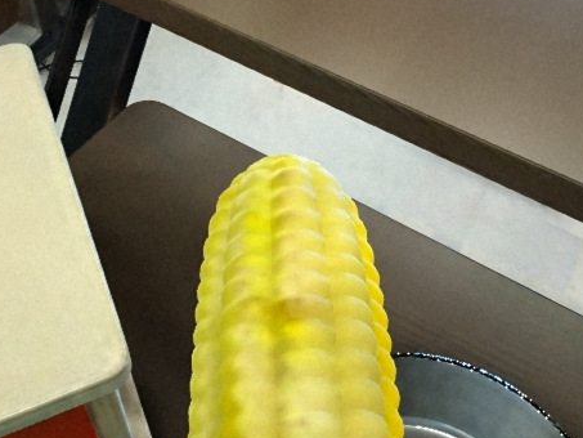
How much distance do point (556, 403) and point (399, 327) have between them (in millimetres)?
72

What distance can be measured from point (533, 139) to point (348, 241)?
0.139 m

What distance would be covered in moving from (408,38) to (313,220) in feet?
0.542

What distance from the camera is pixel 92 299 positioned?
0.680 feet

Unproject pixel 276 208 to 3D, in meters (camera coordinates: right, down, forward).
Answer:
(-0.003, -0.002, 0.119)

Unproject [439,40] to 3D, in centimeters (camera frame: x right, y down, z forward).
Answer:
(5.6, -6.9, 26.1)

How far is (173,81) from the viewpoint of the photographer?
141.2 cm

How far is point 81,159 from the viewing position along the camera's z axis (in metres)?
0.381

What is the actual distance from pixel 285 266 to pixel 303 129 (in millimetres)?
1261

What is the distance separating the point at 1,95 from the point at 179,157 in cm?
14.2

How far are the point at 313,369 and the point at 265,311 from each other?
0.012 meters

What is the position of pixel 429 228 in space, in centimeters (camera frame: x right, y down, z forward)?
(23.9, 1.2, 123.9)

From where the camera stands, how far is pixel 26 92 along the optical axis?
0.254 m

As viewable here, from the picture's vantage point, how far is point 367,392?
0.102 meters

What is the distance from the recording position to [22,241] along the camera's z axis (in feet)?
0.712

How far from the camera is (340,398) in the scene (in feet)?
0.329

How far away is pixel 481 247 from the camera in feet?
4.012

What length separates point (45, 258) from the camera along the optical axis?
8.43 inches
